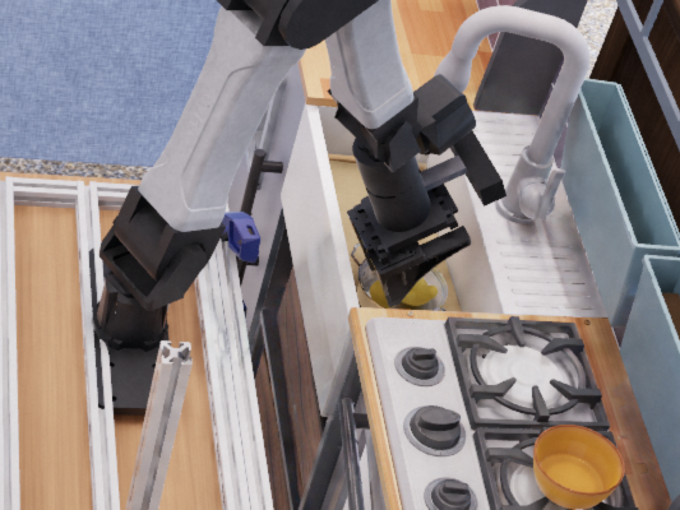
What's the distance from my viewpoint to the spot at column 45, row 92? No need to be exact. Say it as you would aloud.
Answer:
two hundred thirty-eight centimetres
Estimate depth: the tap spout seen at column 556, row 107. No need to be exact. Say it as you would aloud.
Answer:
one hundred seventy-two centimetres
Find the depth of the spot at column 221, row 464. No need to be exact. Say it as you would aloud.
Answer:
one hundred forty-seven centimetres
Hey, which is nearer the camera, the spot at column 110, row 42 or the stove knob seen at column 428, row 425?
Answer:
the stove knob seen at column 428, row 425
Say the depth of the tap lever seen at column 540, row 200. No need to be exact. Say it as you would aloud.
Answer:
one hundred seventy-six centimetres
